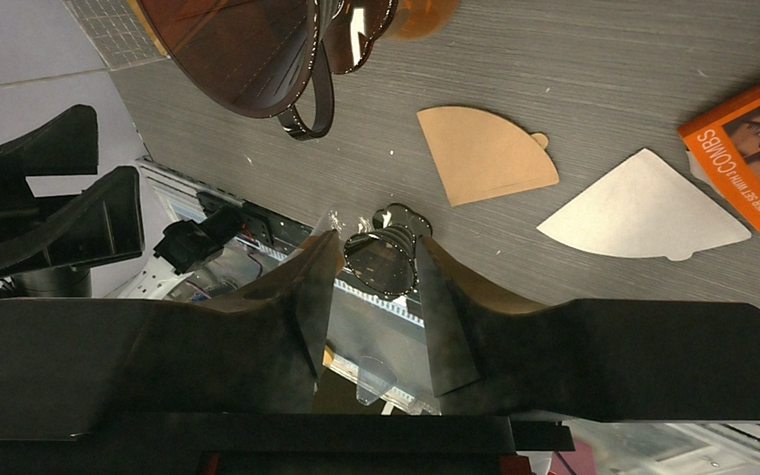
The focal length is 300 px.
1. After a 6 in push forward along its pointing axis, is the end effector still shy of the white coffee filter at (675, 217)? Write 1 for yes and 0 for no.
0
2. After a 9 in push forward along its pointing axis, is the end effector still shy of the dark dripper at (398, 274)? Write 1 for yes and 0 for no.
0
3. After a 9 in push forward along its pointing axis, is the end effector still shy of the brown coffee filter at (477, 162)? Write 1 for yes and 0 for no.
0
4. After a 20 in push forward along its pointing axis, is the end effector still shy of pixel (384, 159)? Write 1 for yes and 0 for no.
0
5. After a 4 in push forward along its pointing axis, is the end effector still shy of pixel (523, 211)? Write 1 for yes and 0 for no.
1
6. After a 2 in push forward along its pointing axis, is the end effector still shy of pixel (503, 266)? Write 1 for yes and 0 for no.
1
